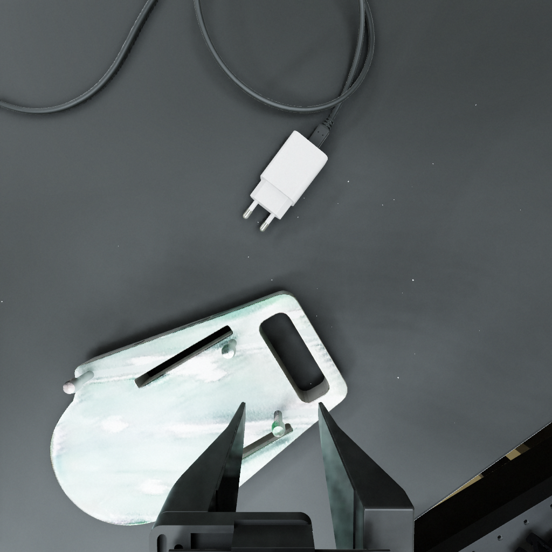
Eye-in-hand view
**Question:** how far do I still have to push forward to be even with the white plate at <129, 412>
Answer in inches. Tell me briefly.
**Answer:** About 2.0 inches.

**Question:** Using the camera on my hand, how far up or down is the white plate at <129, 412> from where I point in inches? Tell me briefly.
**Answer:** Target offset 1.2 inches down.

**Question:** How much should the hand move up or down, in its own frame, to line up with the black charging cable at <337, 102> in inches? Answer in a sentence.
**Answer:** I'd say 9.6 inches up.

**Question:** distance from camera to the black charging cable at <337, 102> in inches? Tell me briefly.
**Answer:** Somewhere near 8.4 inches.

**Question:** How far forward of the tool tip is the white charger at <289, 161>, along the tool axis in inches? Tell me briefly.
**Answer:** Around 1.6 inches to go.

